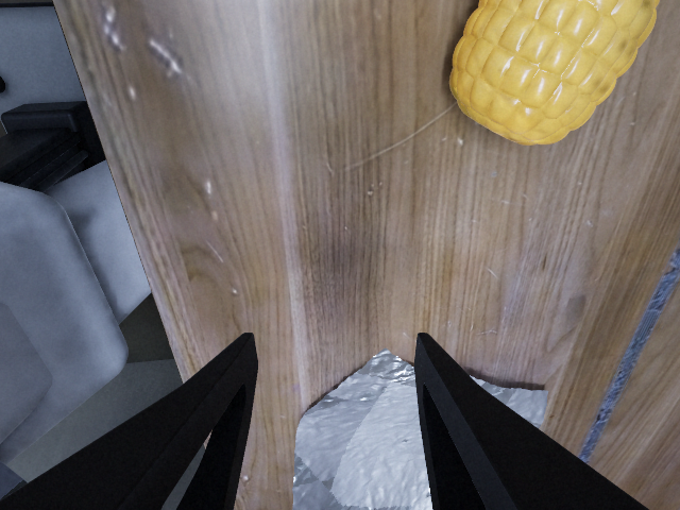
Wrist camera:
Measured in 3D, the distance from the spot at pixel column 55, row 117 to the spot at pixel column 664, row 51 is 89 cm.
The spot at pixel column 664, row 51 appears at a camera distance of 27 cm.
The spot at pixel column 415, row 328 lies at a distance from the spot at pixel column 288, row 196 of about 18 cm.
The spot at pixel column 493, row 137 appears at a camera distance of 29 cm.
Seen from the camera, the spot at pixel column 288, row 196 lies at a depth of 30 cm.
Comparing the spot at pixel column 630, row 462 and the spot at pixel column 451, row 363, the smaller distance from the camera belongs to the spot at pixel column 451, row 363.
